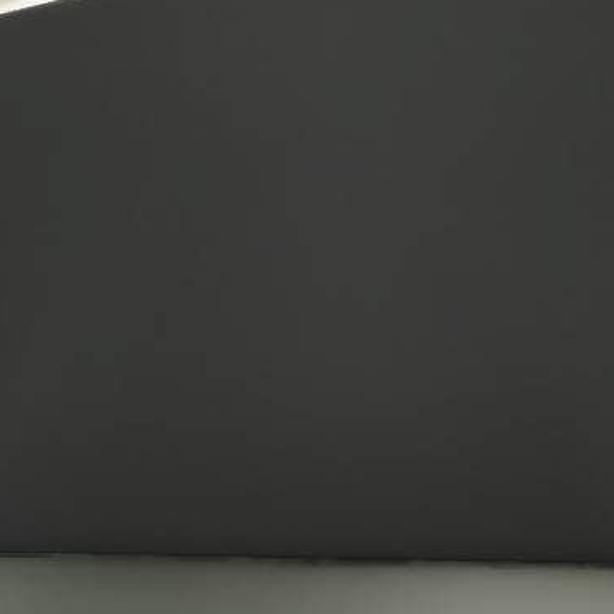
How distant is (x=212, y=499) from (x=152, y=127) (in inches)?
6.03

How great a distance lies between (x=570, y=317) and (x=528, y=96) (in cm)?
7.3

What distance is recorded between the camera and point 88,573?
0.33 meters

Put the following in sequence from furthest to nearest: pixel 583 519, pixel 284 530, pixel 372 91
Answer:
pixel 284 530 → pixel 583 519 → pixel 372 91

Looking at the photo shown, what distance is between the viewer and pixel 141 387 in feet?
0.97

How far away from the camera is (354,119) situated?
24.4cm

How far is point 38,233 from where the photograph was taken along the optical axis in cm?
28.4

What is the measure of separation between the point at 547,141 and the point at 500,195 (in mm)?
21

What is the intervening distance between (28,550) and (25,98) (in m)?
0.21

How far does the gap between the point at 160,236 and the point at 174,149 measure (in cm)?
3.3

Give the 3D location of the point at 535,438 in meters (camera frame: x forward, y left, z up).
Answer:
(0.264, -0.083, -0.048)

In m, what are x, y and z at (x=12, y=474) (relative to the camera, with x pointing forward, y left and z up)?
(0.328, 0.136, -0.078)

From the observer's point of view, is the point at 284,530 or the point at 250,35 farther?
the point at 284,530

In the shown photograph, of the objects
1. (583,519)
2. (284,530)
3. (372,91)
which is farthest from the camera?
(284,530)

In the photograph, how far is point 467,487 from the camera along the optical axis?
0.28m

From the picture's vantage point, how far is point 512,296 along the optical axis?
0.25 meters

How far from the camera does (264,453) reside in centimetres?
29.3

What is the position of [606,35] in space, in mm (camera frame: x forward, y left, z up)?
(221, -87, 78)

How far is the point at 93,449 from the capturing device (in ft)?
1.02

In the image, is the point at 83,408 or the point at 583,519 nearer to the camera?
the point at 583,519

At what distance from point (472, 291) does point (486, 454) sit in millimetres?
64

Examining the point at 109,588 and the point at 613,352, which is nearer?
the point at 613,352

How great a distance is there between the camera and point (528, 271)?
9.71 inches
